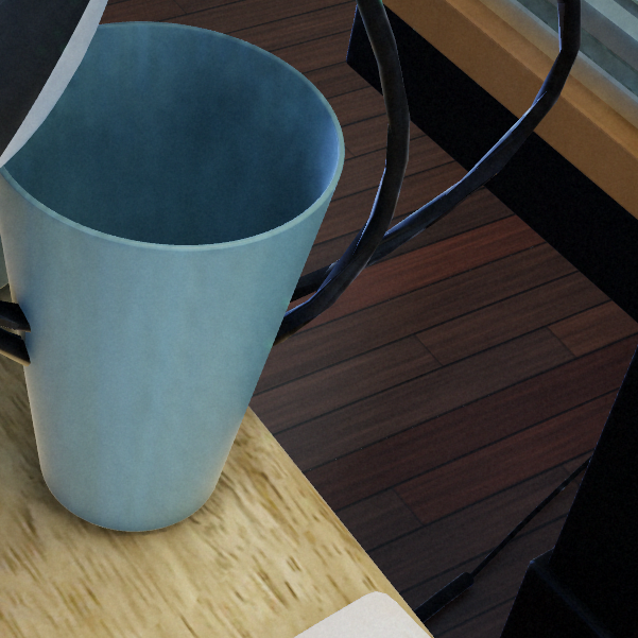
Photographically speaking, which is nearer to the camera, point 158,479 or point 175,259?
point 175,259

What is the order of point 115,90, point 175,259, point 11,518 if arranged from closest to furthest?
1. point 175,259
2. point 115,90
3. point 11,518

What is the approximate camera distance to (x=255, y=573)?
18.61 inches

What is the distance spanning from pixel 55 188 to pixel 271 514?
11.5 cm

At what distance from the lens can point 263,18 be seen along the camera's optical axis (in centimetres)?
227.0

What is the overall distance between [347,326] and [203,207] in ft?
4.597

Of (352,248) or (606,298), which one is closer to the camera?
(352,248)

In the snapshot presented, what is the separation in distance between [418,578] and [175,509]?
3.879 ft

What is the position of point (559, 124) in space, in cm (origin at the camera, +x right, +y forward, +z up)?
(10.9, 76.0, 8.8)

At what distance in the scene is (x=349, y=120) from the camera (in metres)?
2.137

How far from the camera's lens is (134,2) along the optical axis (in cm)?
225.1

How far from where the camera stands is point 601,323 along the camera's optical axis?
193.5 centimetres

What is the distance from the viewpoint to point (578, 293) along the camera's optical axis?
1.966 meters

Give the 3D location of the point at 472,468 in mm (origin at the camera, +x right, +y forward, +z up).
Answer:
(161, 1742, -157)

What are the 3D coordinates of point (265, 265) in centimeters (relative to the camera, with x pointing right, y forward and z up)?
(-1.3, 39.4, 1.2)

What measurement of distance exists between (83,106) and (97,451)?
0.091 m

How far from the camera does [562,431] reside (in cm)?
180.1

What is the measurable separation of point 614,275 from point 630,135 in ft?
0.224

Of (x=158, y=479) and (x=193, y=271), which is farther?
(x=158, y=479)

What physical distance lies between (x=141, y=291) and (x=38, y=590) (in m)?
0.113

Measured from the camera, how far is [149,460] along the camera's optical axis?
1.460ft

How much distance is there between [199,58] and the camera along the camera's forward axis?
442mm

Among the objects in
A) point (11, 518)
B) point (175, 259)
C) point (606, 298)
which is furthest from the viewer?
point (606, 298)
